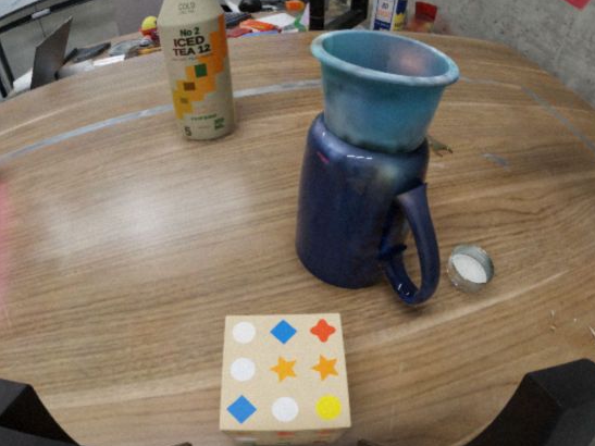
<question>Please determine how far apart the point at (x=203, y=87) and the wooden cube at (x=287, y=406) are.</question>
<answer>28.9 cm.</answer>
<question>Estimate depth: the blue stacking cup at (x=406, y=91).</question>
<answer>14.3 cm.</answer>
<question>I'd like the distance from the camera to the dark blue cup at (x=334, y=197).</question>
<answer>19.1 cm.</answer>
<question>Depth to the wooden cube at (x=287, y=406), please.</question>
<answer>13.5 cm.</answer>
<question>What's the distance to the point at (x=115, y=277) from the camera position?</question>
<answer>24.1 cm.</answer>
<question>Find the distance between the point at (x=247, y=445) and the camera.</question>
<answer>16.8 cm.</answer>
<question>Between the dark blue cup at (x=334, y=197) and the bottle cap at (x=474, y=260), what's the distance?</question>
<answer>15.1 cm.</answer>
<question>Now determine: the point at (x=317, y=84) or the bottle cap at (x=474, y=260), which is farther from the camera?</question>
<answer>The point at (x=317, y=84).</answer>
